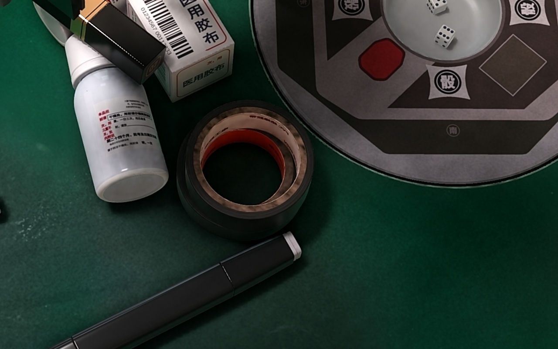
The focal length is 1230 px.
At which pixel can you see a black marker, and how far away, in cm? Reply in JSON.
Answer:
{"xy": [157, 318], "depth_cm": 55.3}

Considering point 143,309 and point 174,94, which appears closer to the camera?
point 143,309

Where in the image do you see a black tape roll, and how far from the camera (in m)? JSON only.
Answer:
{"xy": [273, 123], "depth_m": 0.578}

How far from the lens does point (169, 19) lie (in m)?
0.588

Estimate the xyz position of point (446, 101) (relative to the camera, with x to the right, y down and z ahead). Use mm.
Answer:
(85, -37, 621)

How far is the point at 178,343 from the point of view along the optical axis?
566 mm

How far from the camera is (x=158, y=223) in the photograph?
0.587 m

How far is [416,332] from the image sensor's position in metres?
0.577

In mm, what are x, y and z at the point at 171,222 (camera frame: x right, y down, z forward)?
(-51, 23, 588)

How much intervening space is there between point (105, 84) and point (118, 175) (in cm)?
4.6

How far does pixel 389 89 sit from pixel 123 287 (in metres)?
0.167

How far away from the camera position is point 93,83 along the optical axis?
1.886 ft

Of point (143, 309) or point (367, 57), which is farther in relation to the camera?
point (367, 57)

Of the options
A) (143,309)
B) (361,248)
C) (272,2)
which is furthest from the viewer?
(272,2)

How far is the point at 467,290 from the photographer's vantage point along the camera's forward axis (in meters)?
0.586

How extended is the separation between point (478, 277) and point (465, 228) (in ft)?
0.083

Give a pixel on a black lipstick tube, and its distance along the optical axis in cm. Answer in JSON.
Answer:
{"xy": [104, 37], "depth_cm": 56.6}

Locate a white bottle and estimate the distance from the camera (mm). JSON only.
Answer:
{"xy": [123, 107], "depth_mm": 570}

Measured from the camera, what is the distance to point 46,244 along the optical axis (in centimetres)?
57.9

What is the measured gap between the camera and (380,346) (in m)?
0.573

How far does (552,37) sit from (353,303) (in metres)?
0.180
